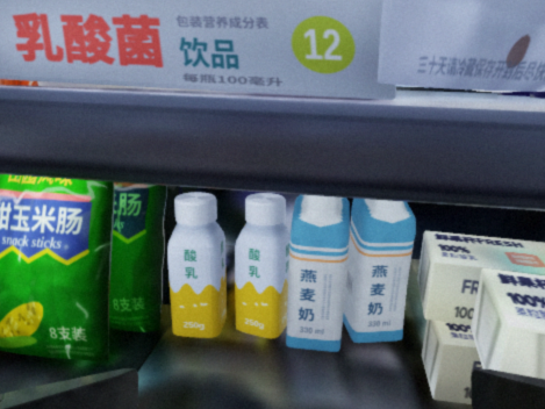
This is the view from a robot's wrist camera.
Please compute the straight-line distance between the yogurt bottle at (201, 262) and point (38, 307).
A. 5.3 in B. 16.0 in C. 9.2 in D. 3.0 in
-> A. 5.3 in
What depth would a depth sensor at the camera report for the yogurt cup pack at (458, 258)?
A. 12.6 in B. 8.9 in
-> A. 12.6 in
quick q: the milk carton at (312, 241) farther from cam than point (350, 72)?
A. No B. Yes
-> B. Yes
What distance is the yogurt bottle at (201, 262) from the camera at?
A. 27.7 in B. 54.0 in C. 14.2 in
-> C. 14.2 in
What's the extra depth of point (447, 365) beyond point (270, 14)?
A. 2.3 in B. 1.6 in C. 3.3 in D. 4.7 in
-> D. 4.7 in
